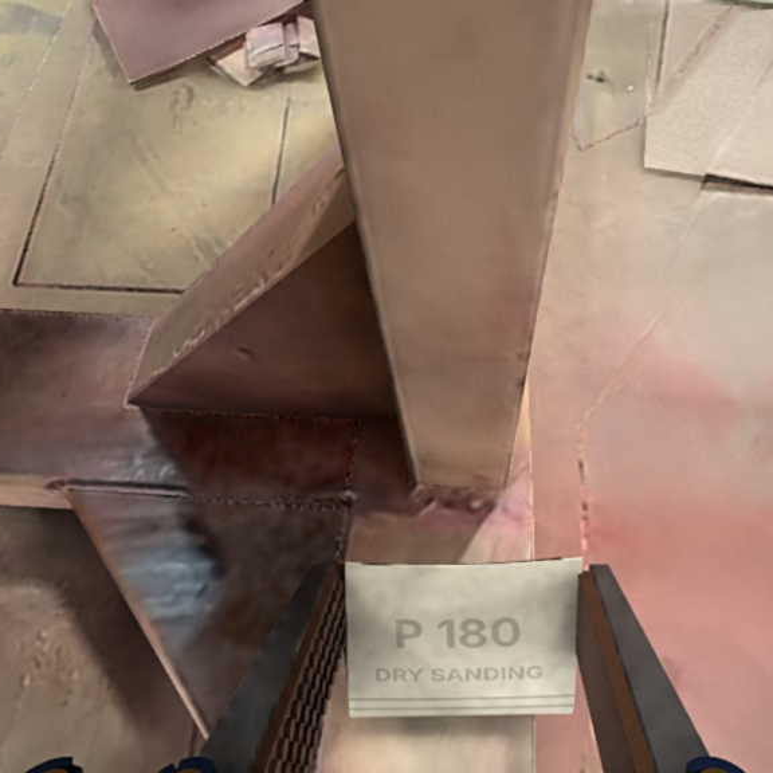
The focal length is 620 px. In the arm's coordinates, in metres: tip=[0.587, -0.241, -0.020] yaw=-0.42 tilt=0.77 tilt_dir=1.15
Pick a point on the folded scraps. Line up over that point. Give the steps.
Folded scraps: at (287, 36)
Where the gripper would land: (461, 609)
Gap right in the image: about -0.100 m
Gap up in the image: about 0.305 m
Image right, in the arm's axes = (cos(yaw), sin(yaw)) = (cos(-0.42), sin(-0.42)) = (0.913, -0.408)
Image up, in the arm's axes = (-sin(yaw), cos(yaw)) = (0.408, 0.913)
Move = gap right * image right + gap up * image up = -0.100 * (0.913, -0.408) + 0.305 * (0.408, 0.913) = (0.033, 0.319) m
New position = tip + move = (0.587, -0.241) + (0.033, 0.319) = (0.620, 0.078) m
Distance to move = sqrt(0.033^2 + 0.319^2) = 0.321 m
Lined up before moving (within 0.02 m)? 0.321 >= 0.02, so no
